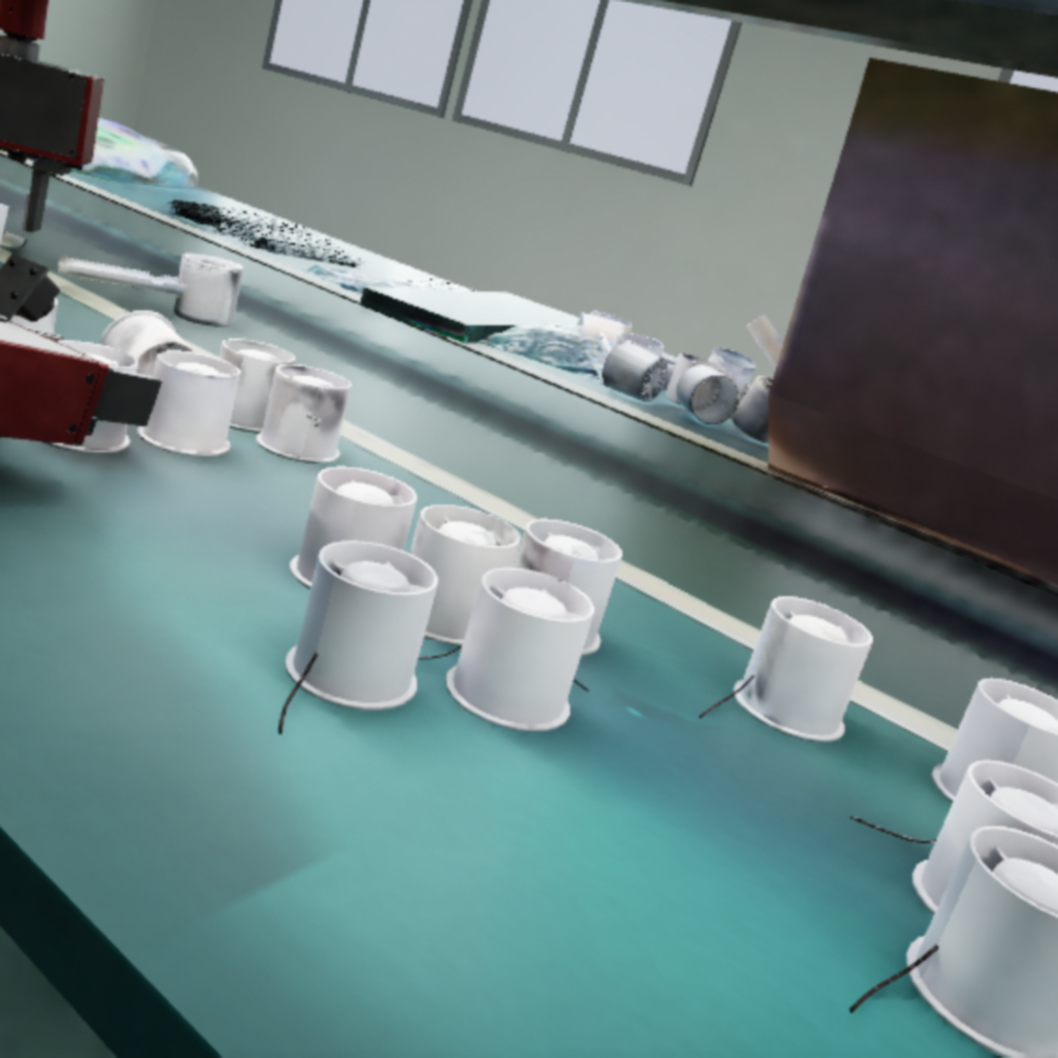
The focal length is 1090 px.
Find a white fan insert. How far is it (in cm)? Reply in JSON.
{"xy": [339, 649], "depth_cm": 43.8}
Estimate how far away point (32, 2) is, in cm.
100.3
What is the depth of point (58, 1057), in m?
1.090
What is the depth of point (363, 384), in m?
0.982
